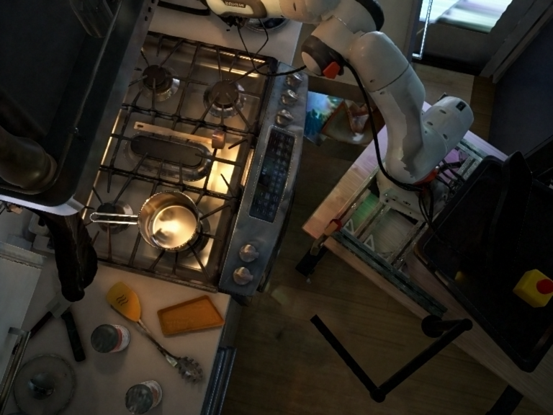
Measured from the camera, the surface at (340, 216) is 1.52 m away.
As the crow flies, the pasta server at (181, 359) to the surface at (248, 204) is 0.49 m.
A string stretched from the black-handled kitchen knife at (74, 336) to the oven mitt at (78, 244) would measure 0.46 m.
Along the camera's viewing axis, the pasta server at (181, 359) is 1.41 m out.
